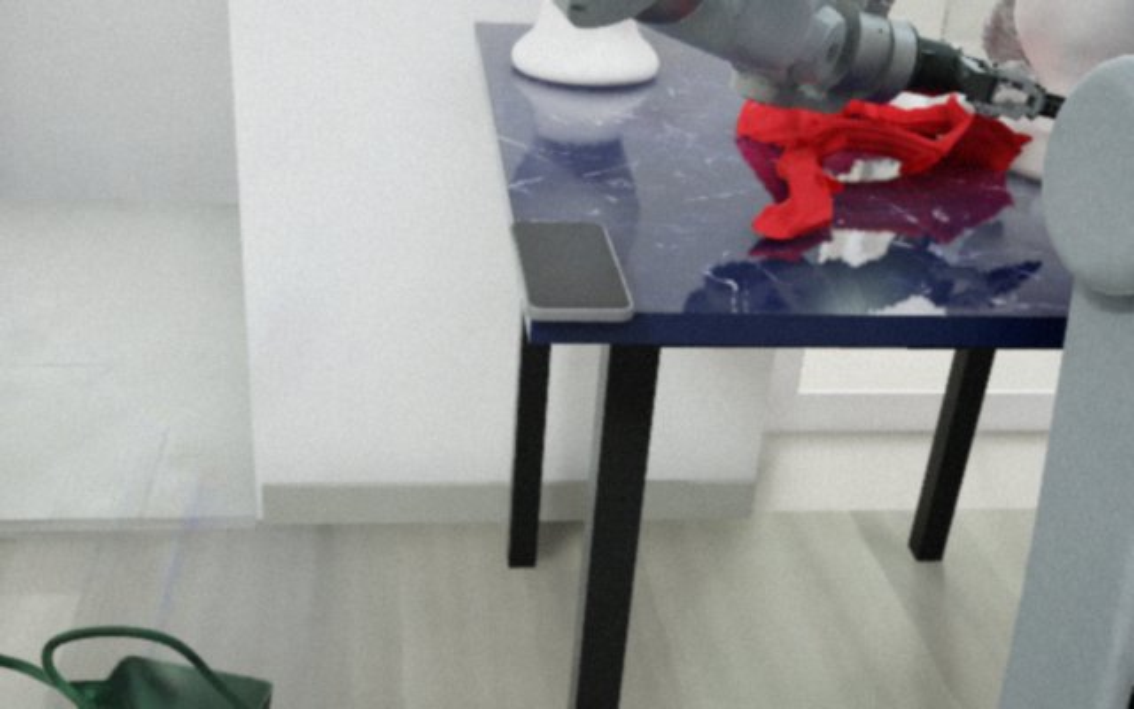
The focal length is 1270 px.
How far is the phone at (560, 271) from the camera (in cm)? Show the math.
Real size ≈ 7.5 cm
Endpoints: (517, 271), (619, 271)
Size in pixels = 619 − 517 = 102 px
Depth = focal length × real size / size in pixels = 1270 × 7.5 / 102 = 93.4 cm
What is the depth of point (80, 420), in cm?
212.4
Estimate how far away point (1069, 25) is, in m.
1.123
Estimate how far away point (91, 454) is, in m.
2.037
